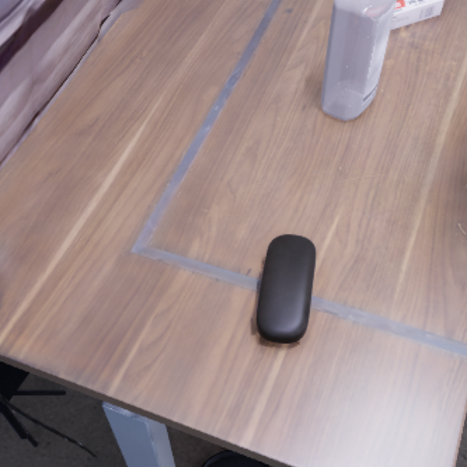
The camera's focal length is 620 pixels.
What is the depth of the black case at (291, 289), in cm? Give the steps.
Actual size ≈ 6.5 cm
Edge pixels: (260, 285), (312, 292)
Apparent size = sqrt((312 - 260)^2 + (292 - 285)^2) = 52 px
Depth = focal length * actual size / apparent size = 620 * 6.5 / 52 = 77.5 cm
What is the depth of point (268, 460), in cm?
70.9
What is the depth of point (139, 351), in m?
0.786
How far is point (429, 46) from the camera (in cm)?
107.9
